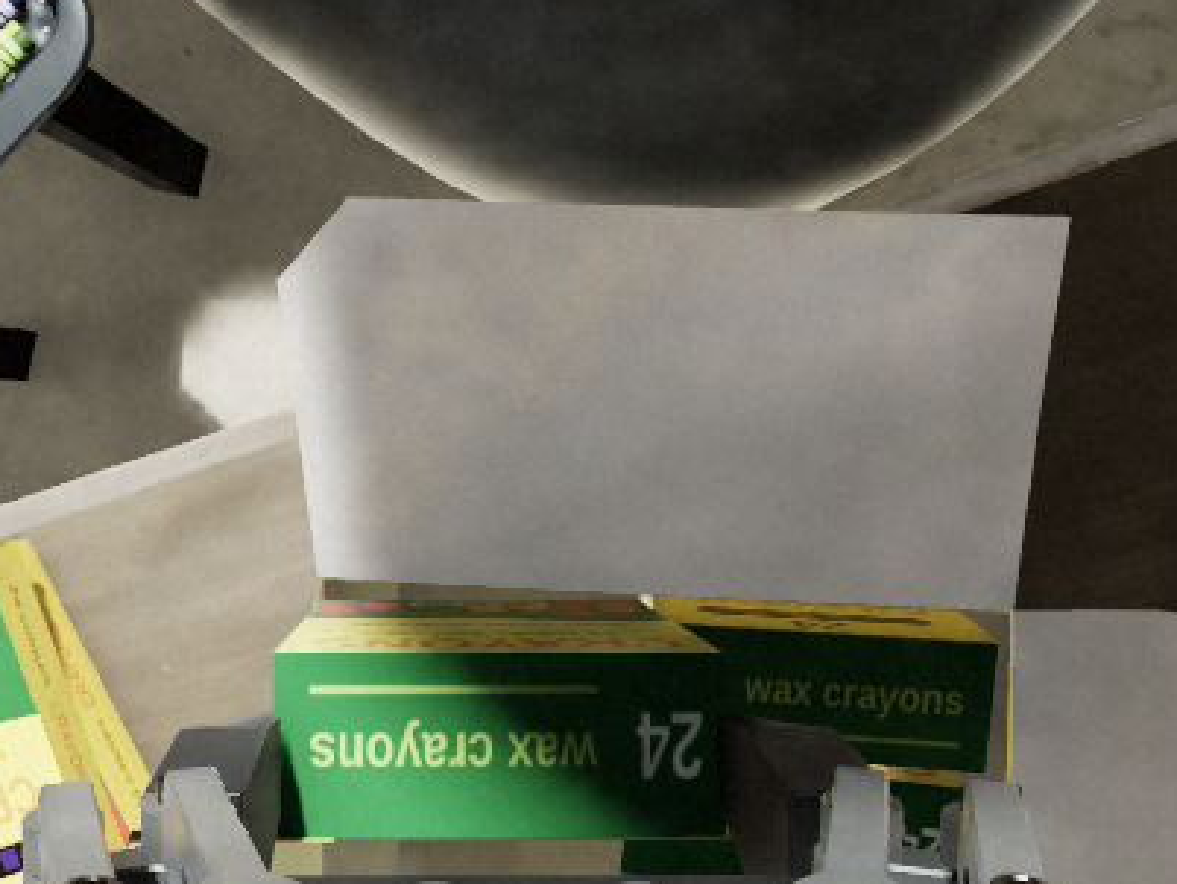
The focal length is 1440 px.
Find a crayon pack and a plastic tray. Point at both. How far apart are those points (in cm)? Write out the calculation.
Crayon pack: pixel (455, 718), depth ≈ 21.6 cm
Plastic tray: pixel (74, 30), depth ≈ 47.7 cm
Difference across the image ≈ 22.1 cm
Depth difference = 47.7 - 21.6 = 26.1 cm
Straight-line distance = sqrt(difference across the image^2 + depth difference^2) = sqrt(22.1^2 + 26.1^2) = 34.2 cm
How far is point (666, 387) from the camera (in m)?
0.27
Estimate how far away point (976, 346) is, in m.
0.26
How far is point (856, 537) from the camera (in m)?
0.28
